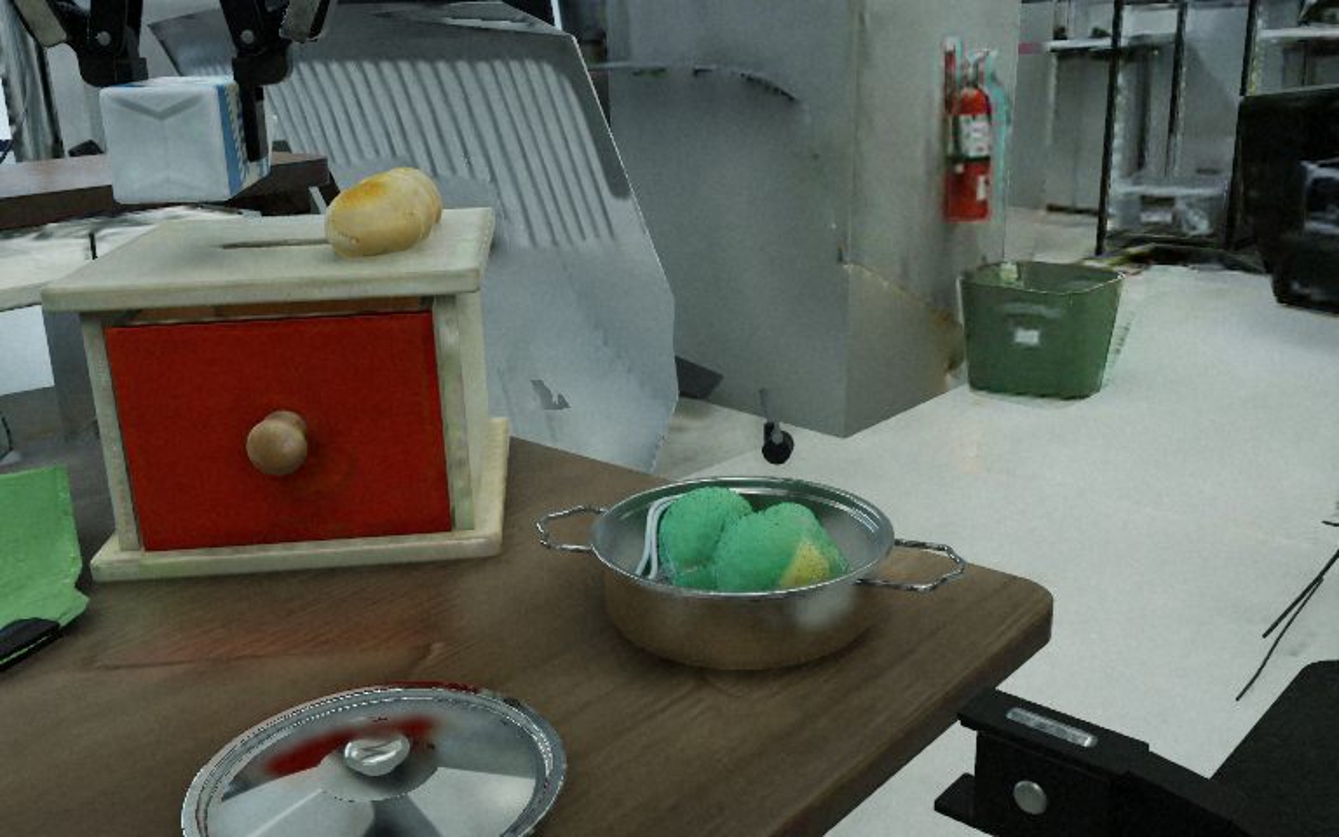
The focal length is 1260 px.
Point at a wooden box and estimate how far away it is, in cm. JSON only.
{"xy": [225, 367], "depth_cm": 44.5}
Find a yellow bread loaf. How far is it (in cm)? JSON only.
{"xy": [356, 231], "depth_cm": 46.0}
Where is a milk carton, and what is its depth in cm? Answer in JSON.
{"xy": [149, 131], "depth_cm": 43.3}
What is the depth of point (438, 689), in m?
0.372
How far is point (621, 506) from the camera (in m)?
0.439
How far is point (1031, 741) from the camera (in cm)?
25.8
